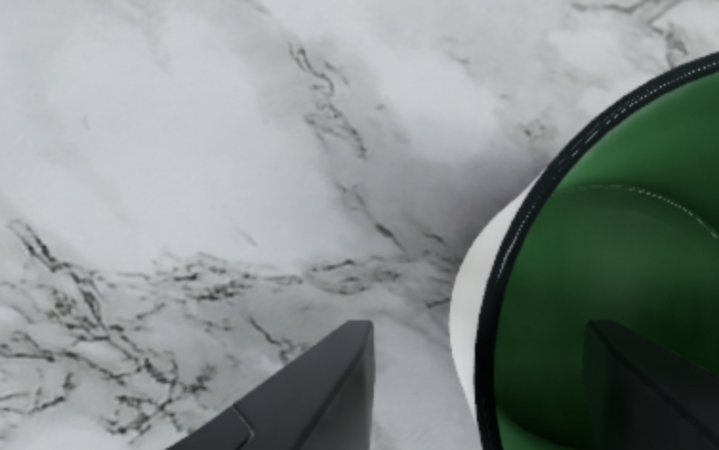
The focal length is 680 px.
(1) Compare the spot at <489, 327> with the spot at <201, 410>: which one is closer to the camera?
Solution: spot at <489, 327>
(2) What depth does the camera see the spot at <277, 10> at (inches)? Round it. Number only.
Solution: 9
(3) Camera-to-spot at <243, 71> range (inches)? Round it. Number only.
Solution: 9
